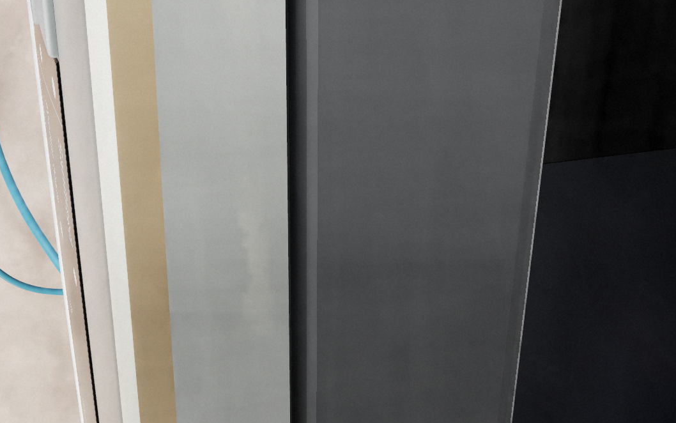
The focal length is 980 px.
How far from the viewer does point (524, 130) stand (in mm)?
106

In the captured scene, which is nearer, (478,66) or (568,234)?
(478,66)

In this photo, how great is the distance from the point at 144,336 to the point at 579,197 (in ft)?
2.739

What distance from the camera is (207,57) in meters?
0.094

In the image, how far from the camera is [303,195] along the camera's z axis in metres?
0.106

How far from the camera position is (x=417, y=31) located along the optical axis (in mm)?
99

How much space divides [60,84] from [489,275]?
0.186ft

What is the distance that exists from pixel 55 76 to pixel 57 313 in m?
0.934

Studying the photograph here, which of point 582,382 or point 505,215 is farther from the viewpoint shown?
point 582,382

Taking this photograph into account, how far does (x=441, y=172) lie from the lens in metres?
0.107

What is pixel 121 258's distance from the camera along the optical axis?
0.337ft

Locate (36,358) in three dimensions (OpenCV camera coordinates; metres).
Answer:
(-0.315, 0.153, 1.028)

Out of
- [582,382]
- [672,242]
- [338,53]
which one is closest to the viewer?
[338,53]

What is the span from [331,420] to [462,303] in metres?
0.022

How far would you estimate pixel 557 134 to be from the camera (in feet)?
3.151

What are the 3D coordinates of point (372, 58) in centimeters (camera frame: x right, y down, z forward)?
(0.4, -1.6, 9.9)

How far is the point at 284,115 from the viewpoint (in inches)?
3.88

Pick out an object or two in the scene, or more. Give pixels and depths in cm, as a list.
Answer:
- blue cable [22,204]: 66.8 cm
